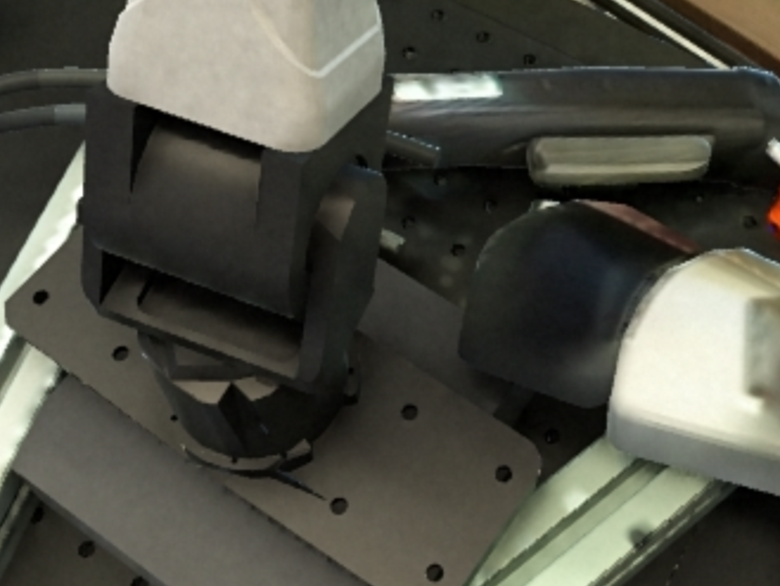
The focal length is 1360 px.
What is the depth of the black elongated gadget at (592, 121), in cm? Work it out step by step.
Physical size ≈ 4.9 cm
Endpoints: (591, 184), (594, 66)
Size in the image = √((594 - 591)² + (184 - 66)²) = 118 px
Distance = focal length × physical size / size in the image = 1360 × 4.9 / 118 = 56.5 cm
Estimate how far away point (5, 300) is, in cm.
52.3
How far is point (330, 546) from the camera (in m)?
0.45
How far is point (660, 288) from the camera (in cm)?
48.4
